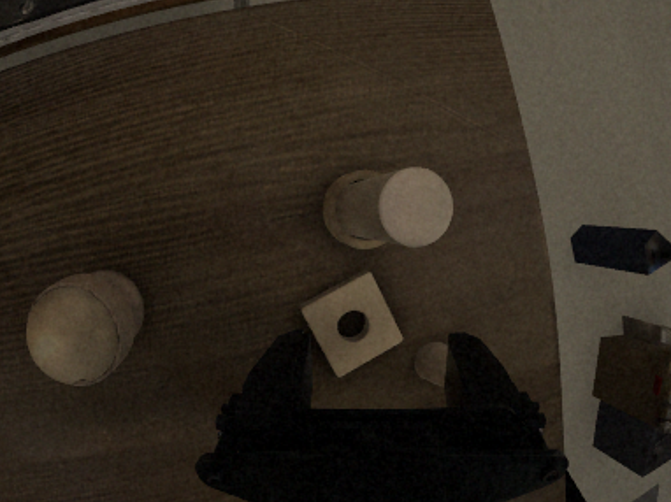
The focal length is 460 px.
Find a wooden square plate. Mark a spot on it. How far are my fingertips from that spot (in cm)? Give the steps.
Where the fingertips would meet: at (378, 359), depth ~ 17.3 cm
Wooden square plate: at (362, 350), depth ~ 24.9 cm
Forward = object depth - fingertip depth = 24.9 - 17.3 = 7.6 cm
Right of the fingertips ~ -0.7 cm
Down from the fingertips ~ 1.7 cm
Straight-line distance = sqrt(forward**2 + right**2 + down**2) = sqrt(7.6**2 + (-0.7)**2 + 1.7**2) = 7.8 cm
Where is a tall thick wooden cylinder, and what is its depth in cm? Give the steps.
Pixel: (415, 193)
Opposite edges: (394, 172), (394, 243)
Span in pixels = 243 - 172 = 71 px
True span ~ 2.6 cm
Distance from the camera = focal length * true span / span in pixels = 460 * 2.6 / 71 = 16.8 cm
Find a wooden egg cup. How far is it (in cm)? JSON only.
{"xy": [111, 294], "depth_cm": 18.0}
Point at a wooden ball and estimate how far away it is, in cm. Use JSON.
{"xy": [76, 327], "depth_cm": 15.2}
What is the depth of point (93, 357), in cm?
15.7
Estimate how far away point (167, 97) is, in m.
0.225
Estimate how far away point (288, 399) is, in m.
0.130
